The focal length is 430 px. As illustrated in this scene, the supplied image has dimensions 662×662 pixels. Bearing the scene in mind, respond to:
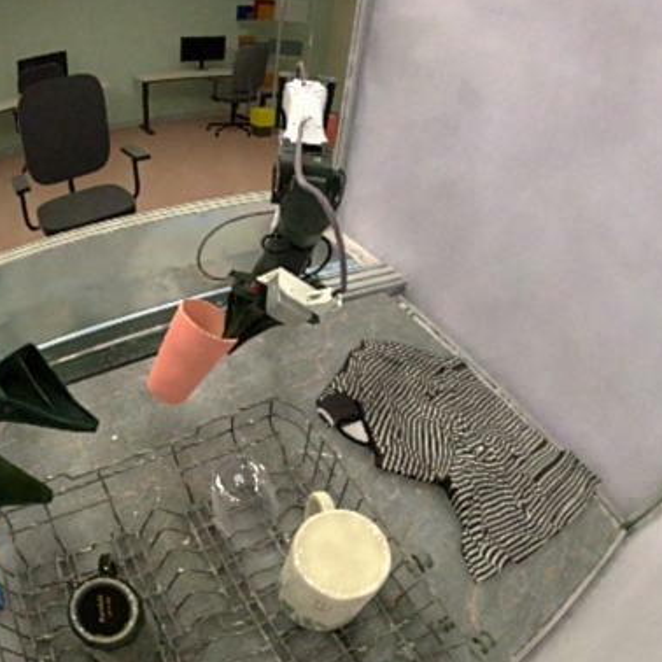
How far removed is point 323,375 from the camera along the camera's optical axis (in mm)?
749

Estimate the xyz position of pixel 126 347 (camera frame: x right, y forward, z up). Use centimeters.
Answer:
(-36.7, 72.1, -2.2)

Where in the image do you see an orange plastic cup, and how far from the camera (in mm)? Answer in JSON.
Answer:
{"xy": [188, 337], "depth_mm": 499}

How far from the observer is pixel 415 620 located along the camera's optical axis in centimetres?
44.2

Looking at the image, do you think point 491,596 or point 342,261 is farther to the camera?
point 491,596

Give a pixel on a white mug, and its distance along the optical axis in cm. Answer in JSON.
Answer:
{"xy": [352, 547], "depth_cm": 39.1}

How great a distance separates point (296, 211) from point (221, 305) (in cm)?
44.9

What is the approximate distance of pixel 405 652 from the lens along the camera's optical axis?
39.9cm

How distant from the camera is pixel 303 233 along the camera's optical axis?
0.447 m

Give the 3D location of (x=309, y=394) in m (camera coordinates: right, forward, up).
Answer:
(-0.036, 0.709, -0.106)

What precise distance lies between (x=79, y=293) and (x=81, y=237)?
29.5 centimetres

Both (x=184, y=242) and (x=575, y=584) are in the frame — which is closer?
(x=575, y=584)

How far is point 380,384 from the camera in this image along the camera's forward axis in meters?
0.715

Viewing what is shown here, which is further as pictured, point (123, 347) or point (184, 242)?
point (184, 242)

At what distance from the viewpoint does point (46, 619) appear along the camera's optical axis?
1.150 feet

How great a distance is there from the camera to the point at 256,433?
0.631 m

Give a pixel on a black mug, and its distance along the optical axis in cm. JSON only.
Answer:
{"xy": [126, 638], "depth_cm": 27.7}

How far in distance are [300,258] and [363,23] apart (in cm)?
72.7

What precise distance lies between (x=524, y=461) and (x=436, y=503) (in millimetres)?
199

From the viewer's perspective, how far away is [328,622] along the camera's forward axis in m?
0.387
